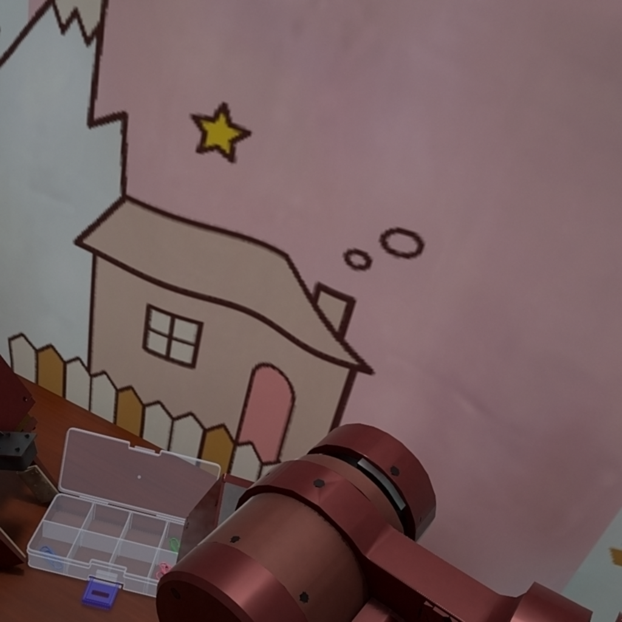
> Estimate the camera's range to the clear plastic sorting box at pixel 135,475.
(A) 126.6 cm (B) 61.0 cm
B
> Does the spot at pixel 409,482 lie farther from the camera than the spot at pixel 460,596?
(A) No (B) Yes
B
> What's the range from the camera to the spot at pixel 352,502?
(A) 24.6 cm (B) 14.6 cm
A
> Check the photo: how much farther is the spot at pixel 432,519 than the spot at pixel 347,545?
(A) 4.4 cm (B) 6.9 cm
A
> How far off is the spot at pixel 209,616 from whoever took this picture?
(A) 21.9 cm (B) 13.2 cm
A
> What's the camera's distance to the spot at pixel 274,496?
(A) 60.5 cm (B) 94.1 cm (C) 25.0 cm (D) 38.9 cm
C
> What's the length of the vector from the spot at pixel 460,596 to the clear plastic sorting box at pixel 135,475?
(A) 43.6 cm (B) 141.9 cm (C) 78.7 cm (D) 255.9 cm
A
